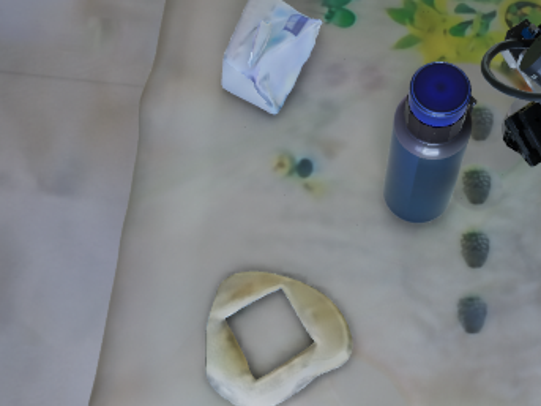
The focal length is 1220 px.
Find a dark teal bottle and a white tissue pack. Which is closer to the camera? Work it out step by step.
Dark teal bottle: at (414, 169), depth ≈ 133.9 cm
White tissue pack: at (287, 38), depth ≈ 149.1 cm
Comparison: 133.9 < 149.1
Answer: dark teal bottle
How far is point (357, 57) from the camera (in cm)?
155.6
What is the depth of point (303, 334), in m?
1.436
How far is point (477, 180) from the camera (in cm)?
150.2
